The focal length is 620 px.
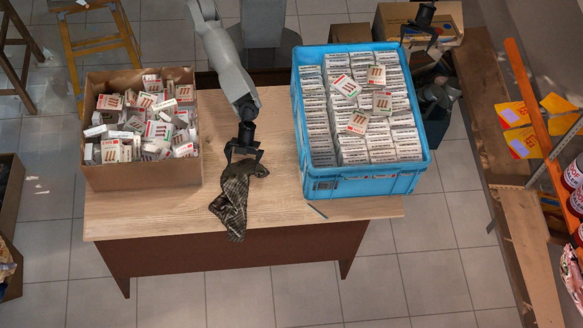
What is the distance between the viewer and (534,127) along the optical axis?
259.7 centimetres

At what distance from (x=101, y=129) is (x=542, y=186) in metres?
1.814

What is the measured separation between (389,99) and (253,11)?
2.267 feet

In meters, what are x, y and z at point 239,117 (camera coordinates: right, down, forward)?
(-0.178, -0.160, 2.145)

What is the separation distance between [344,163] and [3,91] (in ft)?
6.410

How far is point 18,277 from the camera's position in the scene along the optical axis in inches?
110.72

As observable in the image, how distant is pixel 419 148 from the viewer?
219.1 cm

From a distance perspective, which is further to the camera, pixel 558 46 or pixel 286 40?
pixel 286 40

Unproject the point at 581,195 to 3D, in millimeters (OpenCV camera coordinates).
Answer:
(1071, 117, 2298)

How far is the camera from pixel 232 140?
7.162ft

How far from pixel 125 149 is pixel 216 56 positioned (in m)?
0.451

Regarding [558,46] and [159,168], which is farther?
[558,46]

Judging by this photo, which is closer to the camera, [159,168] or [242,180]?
[159,168]

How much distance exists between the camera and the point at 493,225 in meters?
3.055

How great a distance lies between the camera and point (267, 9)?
8.268ft

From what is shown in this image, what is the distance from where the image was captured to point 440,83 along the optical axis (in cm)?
322.7

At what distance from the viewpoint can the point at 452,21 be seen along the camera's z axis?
10.058 feet
